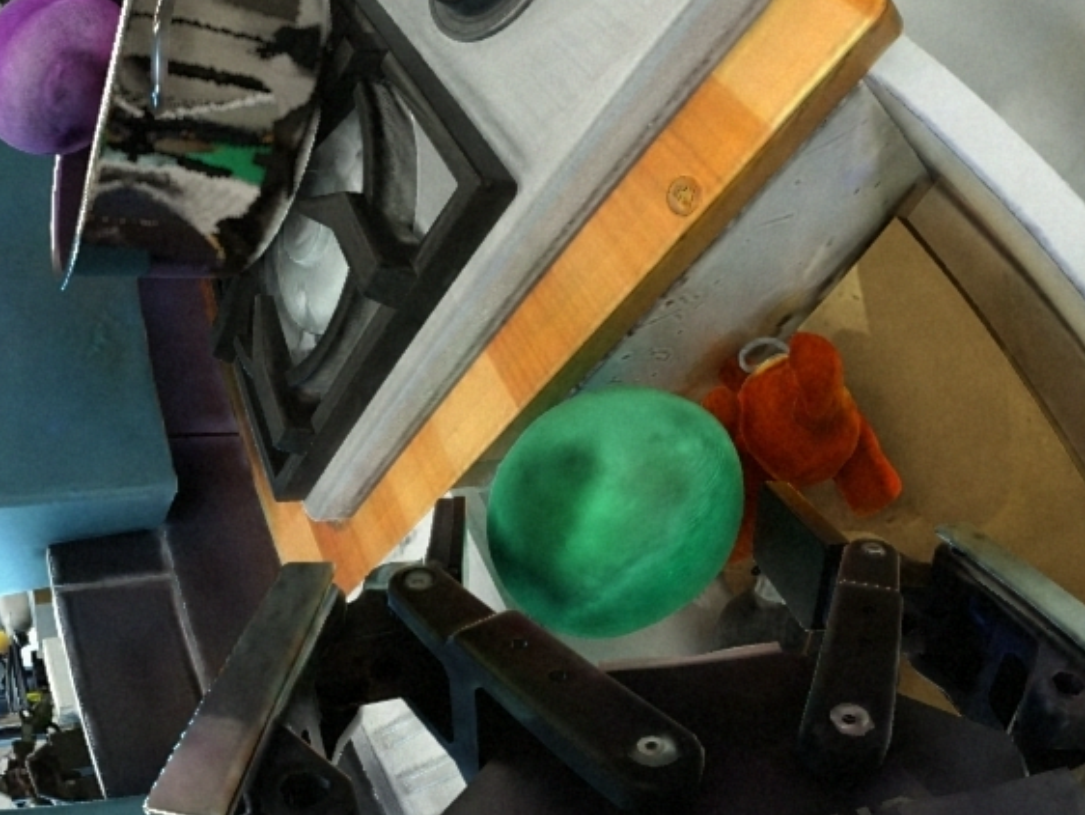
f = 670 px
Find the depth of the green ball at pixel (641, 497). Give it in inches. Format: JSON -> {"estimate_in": 5.3}
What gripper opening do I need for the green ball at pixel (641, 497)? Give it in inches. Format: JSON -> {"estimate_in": 2.4}
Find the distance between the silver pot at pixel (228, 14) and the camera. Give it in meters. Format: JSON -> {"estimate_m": 0.144}
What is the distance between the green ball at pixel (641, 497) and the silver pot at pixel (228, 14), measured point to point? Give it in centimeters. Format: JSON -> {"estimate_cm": 15.4}
